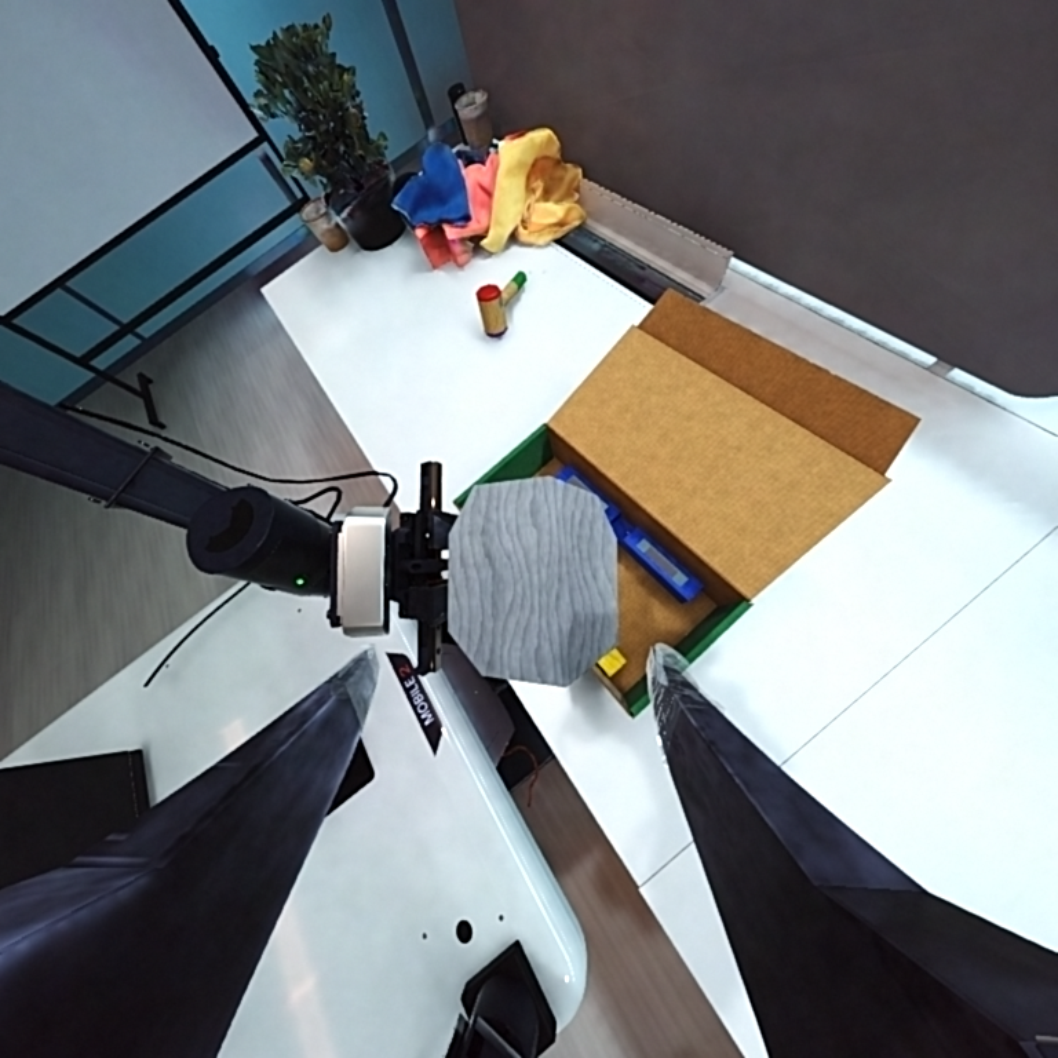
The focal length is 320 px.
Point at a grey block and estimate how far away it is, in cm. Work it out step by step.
Location: (524, 547)
Endpoints: (533, 478), (533, 682)
Size in pixels = 682 − 478 = 204 px
Real size ≈ 8.9 cm
Depth = focal length × real size / size in pixels = 320 × 8.9 / 204 = 14.0 cm
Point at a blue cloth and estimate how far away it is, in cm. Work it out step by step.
Location: (437, 177)
Endpoints: (398, 194), (463, 180)
Size in pixels = √((463 − 398)² + (194 − 180)²) = 66 px
Real size ≈ 13.2 cm
Depth = focal length × real size / size in pixels = 320 × 13.2 / 66 = 64.0 cm
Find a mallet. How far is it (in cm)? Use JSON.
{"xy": [491, 299], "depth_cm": 54.6}
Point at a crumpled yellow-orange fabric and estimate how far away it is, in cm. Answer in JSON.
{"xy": [548, 183], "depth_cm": 64.4}
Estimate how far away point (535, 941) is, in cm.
33.1
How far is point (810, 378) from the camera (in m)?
0.30
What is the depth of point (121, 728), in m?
0.51
